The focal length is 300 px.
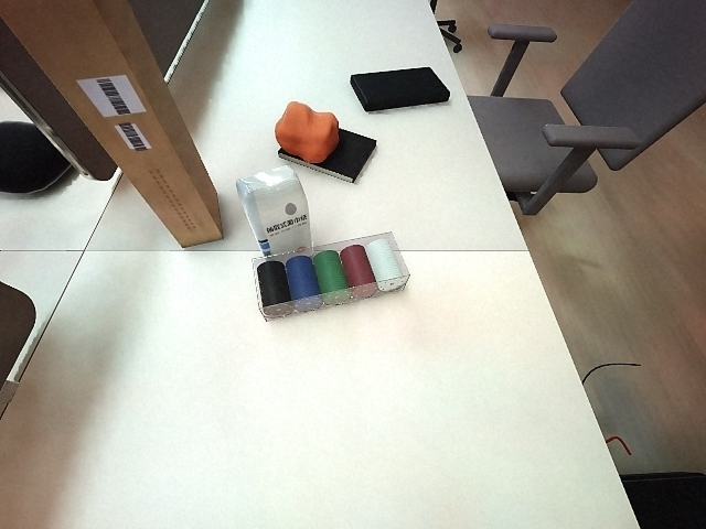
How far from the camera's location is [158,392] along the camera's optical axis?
35.6 centimetres

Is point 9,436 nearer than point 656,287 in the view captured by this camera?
Yes

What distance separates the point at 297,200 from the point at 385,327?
209 millimetres

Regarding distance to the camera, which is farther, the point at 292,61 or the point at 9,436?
the point at 292,61

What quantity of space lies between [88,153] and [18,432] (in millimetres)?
373

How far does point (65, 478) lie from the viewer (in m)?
0.310

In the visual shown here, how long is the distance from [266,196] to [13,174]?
0.441 m

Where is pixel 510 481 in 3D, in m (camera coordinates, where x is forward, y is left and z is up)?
(0.332, -0.176, -0.243)

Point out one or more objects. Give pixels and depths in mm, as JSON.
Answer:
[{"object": "black case", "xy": [420, 79], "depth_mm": 704}, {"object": "dark notebook", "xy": [351, 165], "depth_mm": 554}, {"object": "tall carton", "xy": [104, 86], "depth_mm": 258}]

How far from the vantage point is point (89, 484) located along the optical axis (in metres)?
0.309

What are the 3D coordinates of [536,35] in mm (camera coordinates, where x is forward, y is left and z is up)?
(1047, -648, 808)

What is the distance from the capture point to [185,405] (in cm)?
35.1

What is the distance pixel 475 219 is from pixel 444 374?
27.9 cm

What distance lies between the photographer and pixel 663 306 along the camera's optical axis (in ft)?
4.314

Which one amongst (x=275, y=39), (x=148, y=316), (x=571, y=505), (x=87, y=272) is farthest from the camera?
(x=275, y=39)

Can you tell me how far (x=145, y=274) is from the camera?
0.433 m

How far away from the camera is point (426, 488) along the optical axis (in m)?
0.324

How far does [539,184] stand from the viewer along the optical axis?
38.72 inches
